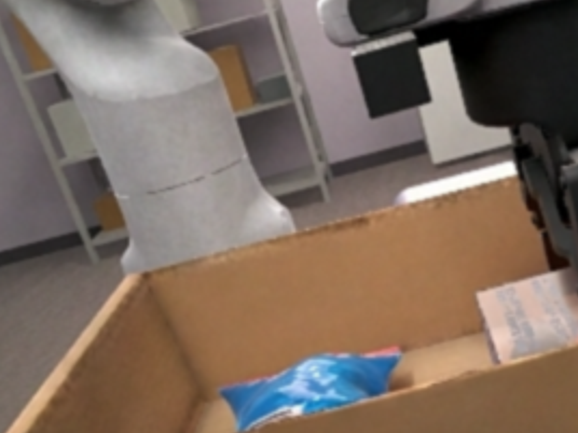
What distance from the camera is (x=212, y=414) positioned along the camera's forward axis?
0.583m

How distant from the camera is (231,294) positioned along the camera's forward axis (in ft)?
1.903

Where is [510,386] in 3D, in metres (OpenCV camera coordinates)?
(0.088, 0.068, 0.306)

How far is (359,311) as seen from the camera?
22.56 inches

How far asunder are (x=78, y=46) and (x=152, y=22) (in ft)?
0.223

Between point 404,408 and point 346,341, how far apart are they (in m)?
0.268

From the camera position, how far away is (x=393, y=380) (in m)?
0.544

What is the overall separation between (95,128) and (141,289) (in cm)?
14.0

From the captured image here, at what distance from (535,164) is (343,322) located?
269 mm

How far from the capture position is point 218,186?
24.98 inches

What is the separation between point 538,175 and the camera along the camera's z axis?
13.14 inches

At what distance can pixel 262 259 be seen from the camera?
0.571m

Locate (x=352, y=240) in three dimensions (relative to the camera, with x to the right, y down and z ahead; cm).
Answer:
(4.5, 1.7, 56.1)

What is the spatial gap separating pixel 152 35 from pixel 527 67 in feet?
1.349

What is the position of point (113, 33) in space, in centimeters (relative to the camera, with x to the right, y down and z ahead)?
(-13.2, -14.0, 64.4)

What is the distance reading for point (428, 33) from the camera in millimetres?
330

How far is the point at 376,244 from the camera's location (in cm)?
56.0

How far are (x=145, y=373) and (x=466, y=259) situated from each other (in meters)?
0.231
